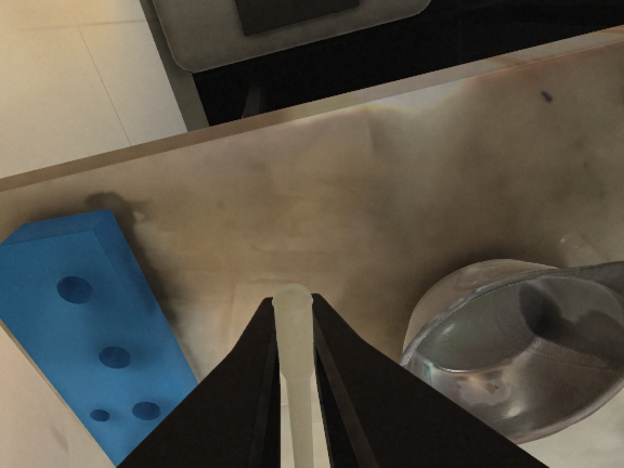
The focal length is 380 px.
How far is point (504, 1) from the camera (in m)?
0.84
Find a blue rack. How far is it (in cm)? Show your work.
Position in the image: (88, 354)
Edges: (40, 368), (148, 284)
Apparent size = sqrt((148 - 40)^2 + (368 - 284)^2) = 137 px
Actual size: about 5.2 cm
Distance from the camera = focal length * actual size / apparent size = 380 * 5.2 / 137 = 14.4 cm
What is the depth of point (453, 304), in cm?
12.5
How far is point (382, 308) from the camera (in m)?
0.16
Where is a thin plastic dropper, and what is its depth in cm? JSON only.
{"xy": [289, 350], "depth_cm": 10.5}
